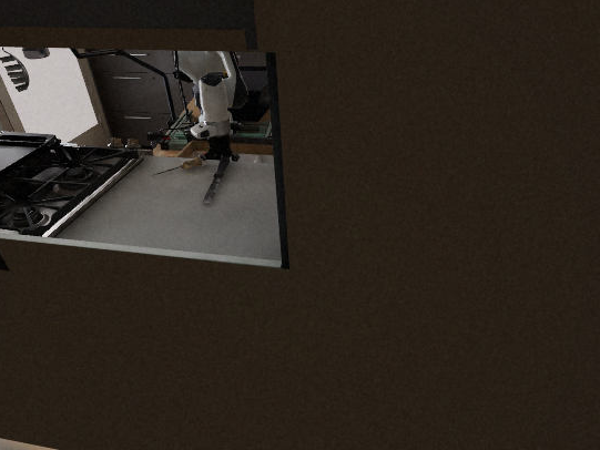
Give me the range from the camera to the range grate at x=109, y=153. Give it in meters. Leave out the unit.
1.52

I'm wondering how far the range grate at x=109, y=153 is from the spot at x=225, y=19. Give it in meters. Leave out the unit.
1.07

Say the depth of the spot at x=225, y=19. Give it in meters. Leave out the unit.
0.61

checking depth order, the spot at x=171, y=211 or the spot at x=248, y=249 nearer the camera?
spot at x=248, y=249

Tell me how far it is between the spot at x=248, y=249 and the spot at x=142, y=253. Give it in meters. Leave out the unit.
0.26

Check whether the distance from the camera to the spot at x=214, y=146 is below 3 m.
Yes

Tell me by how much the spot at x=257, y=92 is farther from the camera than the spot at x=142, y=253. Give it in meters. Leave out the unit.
1.18

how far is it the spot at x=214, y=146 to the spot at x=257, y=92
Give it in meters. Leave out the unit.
0.70

